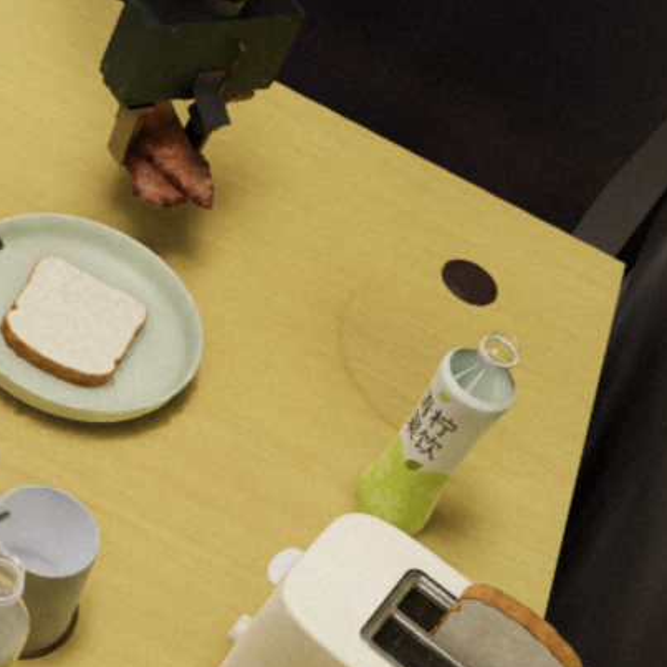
1. The spot at pixel x=373, y=561 or the white bottle at pixel x=391, y=485, farther from camera?
Looks like the white bottle at pixel x=391, y=485.
2. What distance separates the brown steak at pixel x=143, y=181 from the camera (m)? No need to be exact.
The camera is 1.5 metres from the brown steak at pixel x=143, y=181.
3. What's the depth of the spot at pixel x=454, y=409 in this frame (m)? No need to be exact.
That's 1.4 metres.
4. Is the spot at pixel x=277, y=634 or is the spot at pixel x=283, y=25 the farther one from the camera?
The spot at pixel x=283, y=25, by depth.
5. If you stretched a string from the white bottle at pixel x=391, y=485 straight to the spot at pixel x=179, y=194, how long would it be (m)? No need to be exact.
Straight line: 0.3 metres.
6. is the spot at pixel x=124, y=247 closer than 4 metres to the camera
(Y/N)
Y.
7. What distance is the spot at pixel x=179, y=194 from the camera at (m)? No need to be exact.
The depth is 1.5 metres.
8. In this picture, how far from the camera is the spot at pixel x=12, y=528 (m)? No need to be exact.
It's 1.3 metres away.
